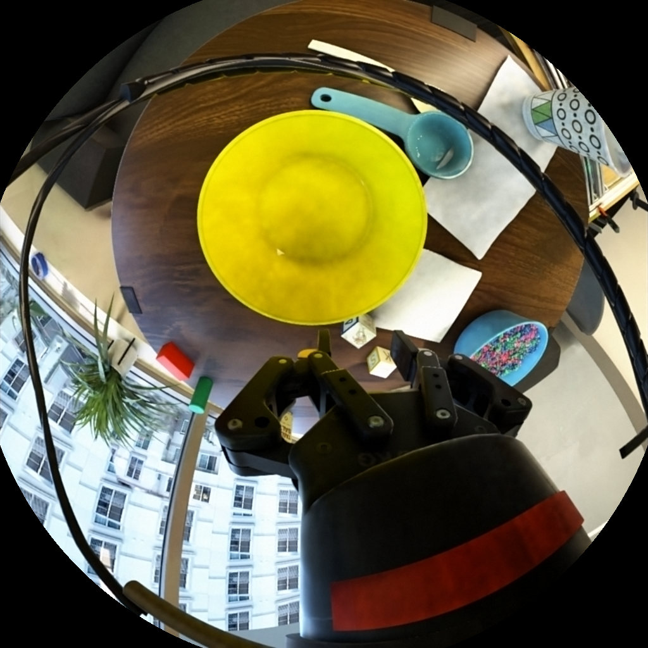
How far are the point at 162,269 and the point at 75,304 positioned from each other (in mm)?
693

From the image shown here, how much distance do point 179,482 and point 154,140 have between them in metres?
0.842

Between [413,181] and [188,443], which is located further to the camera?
[188,443]

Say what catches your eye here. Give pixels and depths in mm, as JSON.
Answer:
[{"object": "green cylinder", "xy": [195, 400], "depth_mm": 343}, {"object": "teal measuring scoop", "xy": [432, 136], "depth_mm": 156}, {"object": "potted green plant", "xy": [105, 390], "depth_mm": 458}, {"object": "yellow bowl", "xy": [307, 217], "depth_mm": 214}, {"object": "toy block", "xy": [375, 362], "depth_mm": 324}, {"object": "red block", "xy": [184, 370], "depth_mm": 334}]

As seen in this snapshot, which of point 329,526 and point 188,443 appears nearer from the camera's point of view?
point 329,526

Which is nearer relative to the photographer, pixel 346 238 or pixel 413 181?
pixel 413 181

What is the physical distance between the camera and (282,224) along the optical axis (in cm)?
21.8

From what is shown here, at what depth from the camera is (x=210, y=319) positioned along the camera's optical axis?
0.301m

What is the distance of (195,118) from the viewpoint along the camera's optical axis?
141mm

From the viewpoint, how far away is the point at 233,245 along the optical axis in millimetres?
193

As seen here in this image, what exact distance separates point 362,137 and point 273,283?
0.150 meters

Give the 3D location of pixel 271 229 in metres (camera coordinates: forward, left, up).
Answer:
(0.220, 0.052, 0.094)

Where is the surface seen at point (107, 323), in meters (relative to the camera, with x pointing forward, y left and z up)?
(0.399, 0.510, 0.001)

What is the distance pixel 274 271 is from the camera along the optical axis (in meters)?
0.228

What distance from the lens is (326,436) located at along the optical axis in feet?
0.243

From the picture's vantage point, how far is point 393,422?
0.081m

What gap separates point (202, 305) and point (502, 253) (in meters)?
0.396

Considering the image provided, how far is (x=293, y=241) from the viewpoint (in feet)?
0.754
